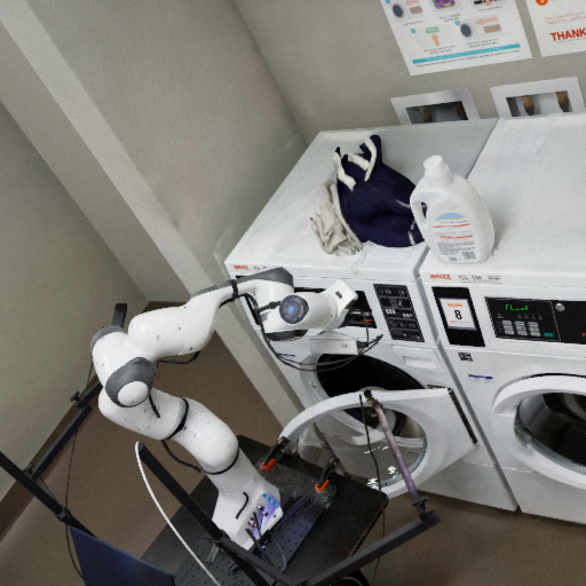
Prompt: Which lies at a shorter distance from the camera: point <131, 498> or the beige cloth seen at <333, 219>?
Response: The beige cloth seen at <333, 219>

Prompt: Compared to the translucent white detergent bottle seen at <454, 224>, how much farther from the lens is point <313, 13> in feet?
Response: 2.2 ft

Prompt: how far is point <131, 498> from the beige cloth seen at <333, 219> in real life
Answer in feet.
Response: 6.2 ft

Prompt: Does the navy blue cloth seen at <369, 214> lie farther from the camera than point <364, 64>?
Response: No

